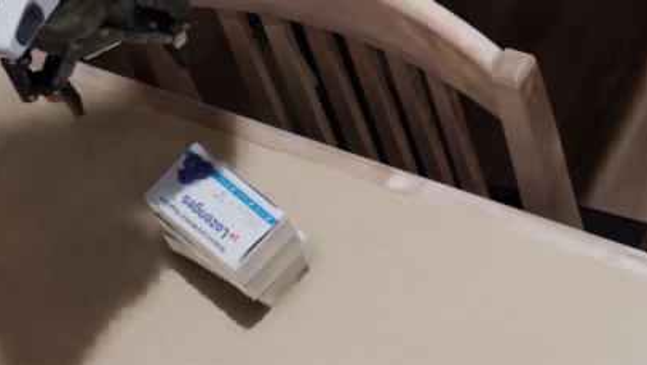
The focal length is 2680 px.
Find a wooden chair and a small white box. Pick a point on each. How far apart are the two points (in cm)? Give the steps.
Wooden chair: pixel (425, 44), depth ~ 229.8 cm
Small white box: pixel (226, 200), depth ~ 225.5 cm
Offset in the image plane ~ 21.6 cm
Depth offset = 229.8 - 225.5 = 4.3 cm
Straight-line distance = sqrt(offset in the image plane**2 + depth offset**2) = sqrt(21.6**2 + 4.3**2) = 22.0 cm
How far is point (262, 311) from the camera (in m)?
2.307
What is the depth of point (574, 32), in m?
3.306
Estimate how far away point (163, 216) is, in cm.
229.6
